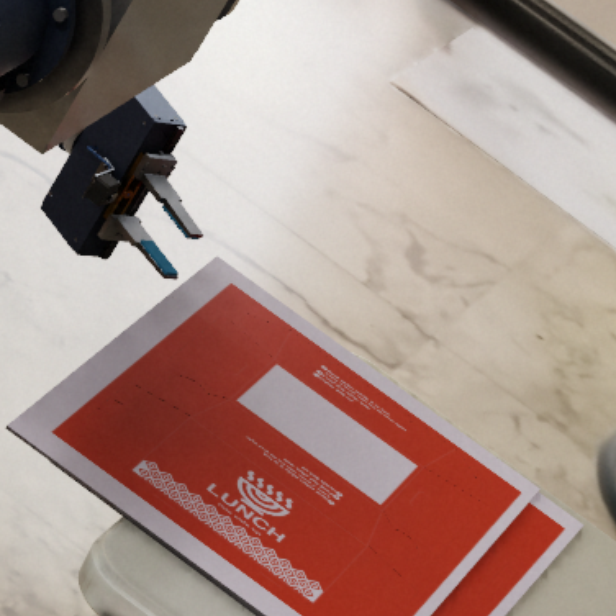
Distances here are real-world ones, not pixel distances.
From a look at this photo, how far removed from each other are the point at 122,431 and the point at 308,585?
21.5 cm

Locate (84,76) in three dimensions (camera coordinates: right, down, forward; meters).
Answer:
(-0.168, -0.174, 3.081)

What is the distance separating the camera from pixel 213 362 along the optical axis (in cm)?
377.5

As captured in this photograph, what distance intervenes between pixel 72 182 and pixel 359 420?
357mm

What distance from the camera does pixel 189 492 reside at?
3577mm

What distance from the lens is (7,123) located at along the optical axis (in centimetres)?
316.0

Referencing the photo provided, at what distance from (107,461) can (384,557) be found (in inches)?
10.90

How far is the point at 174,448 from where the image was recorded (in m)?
3.623

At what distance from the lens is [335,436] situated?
377.9 cm

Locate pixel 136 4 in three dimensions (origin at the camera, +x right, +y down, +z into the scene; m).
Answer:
(-0.129, -0.230, 3.108)

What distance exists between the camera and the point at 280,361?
12.598 feet

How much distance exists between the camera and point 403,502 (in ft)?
12.296

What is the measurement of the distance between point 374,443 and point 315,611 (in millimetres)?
316

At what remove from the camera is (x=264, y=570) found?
11.606ft

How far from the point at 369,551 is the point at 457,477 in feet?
0.691

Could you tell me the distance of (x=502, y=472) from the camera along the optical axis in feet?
12.740

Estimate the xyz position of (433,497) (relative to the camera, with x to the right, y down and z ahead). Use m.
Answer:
(0.115, 0.174, 3.781)
